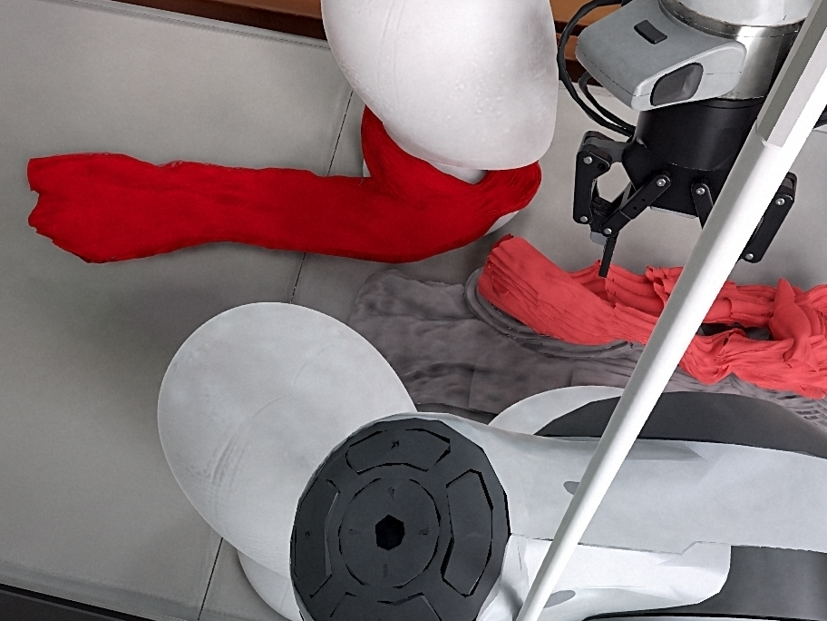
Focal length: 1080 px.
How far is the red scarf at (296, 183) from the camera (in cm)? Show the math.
Physical size ≈ 48.5 cm
Edges: (29, 183), (540, 184)
Apparent size = sqrt((540 - 29)^2 + (184 - 183)^2) = 511 px
Depth = focal length * physical size / apparent size = 1080 * 48.5 / 511 = 102.5 cm
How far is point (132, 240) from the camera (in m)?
1.010
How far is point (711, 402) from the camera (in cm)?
32.6
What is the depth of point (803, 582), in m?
0.289
